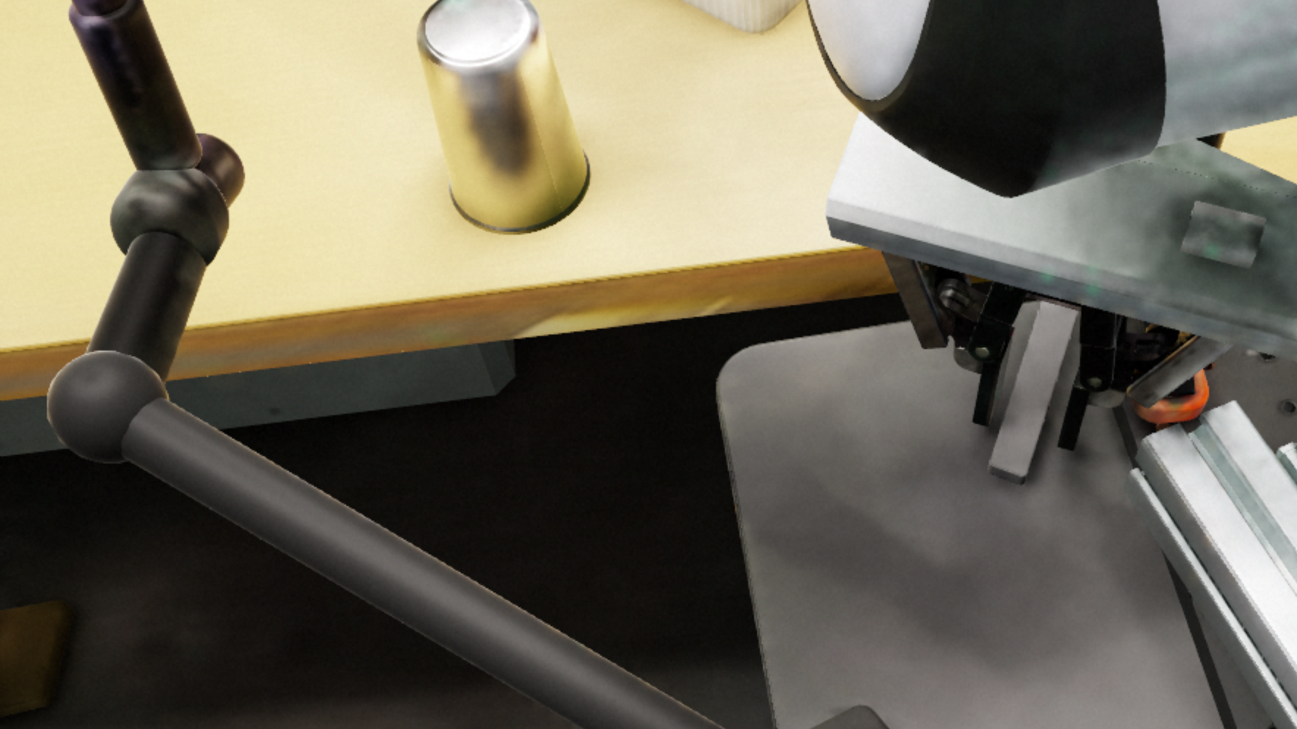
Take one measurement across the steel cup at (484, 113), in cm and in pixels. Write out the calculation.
Actual size ≈ 5.6 cm
Edges: (437, 130), (562, 88)
Size in the image = √((562 - 437)² + (130 - 88)²) = 132 px
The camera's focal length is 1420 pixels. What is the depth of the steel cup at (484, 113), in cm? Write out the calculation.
Depth = focal length · actual size / size in the image = 1420 · 5.6 / 132 = 60.2 cm
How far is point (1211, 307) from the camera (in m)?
0.358
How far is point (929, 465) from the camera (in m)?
0.565
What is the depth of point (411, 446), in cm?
145.4
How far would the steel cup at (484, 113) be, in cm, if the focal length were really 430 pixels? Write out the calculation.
Depth = focal length · actual size / size in the image = 430 · 5.6 / 132 = 18.2 cm
